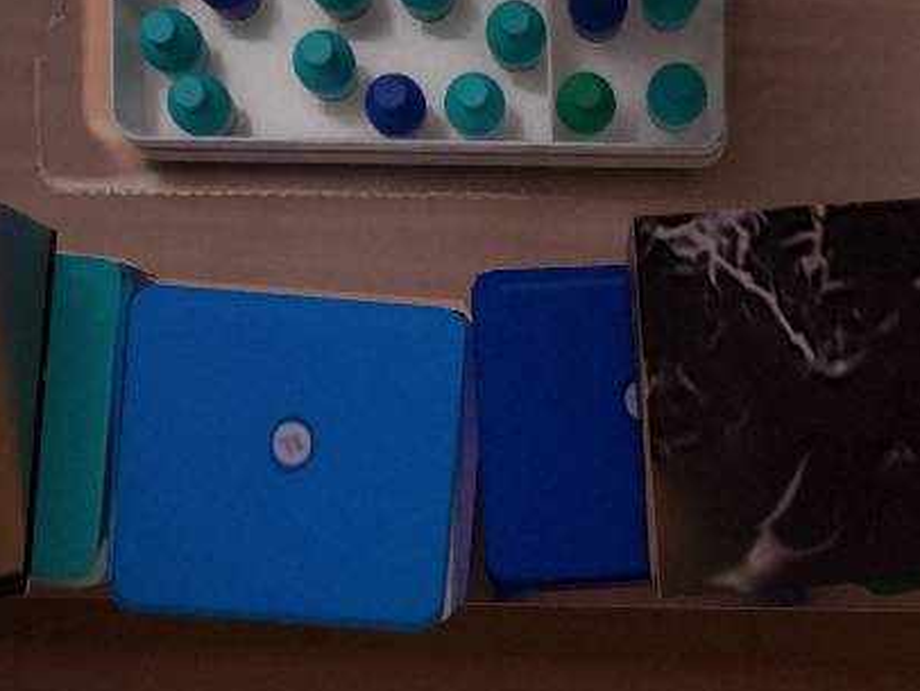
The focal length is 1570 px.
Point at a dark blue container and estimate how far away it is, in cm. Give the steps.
Position in the image: (540, 363)
Opposite edges: (551, 267), (568, 591)
Span in pixels = √((568 - 551)² + (591 - 267)²) = 324 px
True span ≈ 11.8 cm
Depth = focal length × true span / span in pixels = 1570 × 11.8 / 324 = 57.2 cm
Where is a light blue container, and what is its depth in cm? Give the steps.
Position in the image: (356, 522)
Opposite edges: (120, 444), (475, 469)
Span in pixels = √((475 - 120)² + (469 - 444)²) = 356 px
True span ≈ 13.4 cm
Depth = focal length × true span / span in pixels = 1570 × 13.4 / 356 = 59.1 cm
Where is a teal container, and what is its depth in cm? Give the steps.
Position in the image: (91, 386)
Opposite edges: (81, 586), (107, 256)
Span in pixels = √((107 - 81)² + (586 - 256)²) = 331 px
True span ≈ 11.9 cm
Depth = focal length × true span / span in pixels = 1570 × 11.9 / 331 = 56.4 cm
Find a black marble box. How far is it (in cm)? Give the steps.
Position in the image: (903, 399)
Opposite edges: (826, 204), (850, 582)
Span in pixels = √((850 - 826)² + (582 - 204)²) = 379 px
True span ≈ 12.5 cm
Depth = focal length × true span / span in pixels = 1570 × 12.5 / 379 = 51.8 cm
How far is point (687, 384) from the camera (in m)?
0.516
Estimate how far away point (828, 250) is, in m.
0.517
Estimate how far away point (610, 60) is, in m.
0.684
